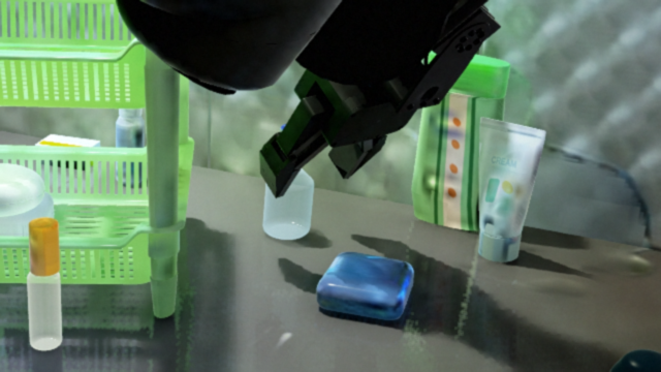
Who is nearer to the camera, the orange capped bottle located at <41, 299> or pixel <146, 42>? pixel <146, 42>
Who is nearer to the camera, the cream tube located at <514, 163> or pixel <238, 12>? pixel <238, 12>
Who is nearer to the camera, pixel <46, 28> or pixel <171, 174>? pixel <171, 174>
Give me the direct distance from the cream tube located at <514, 163> to the orange capped bottle located at <41, 299>. around 15.2 in
distance camera the shiny blue block located at <358, 281> around 32.8 in
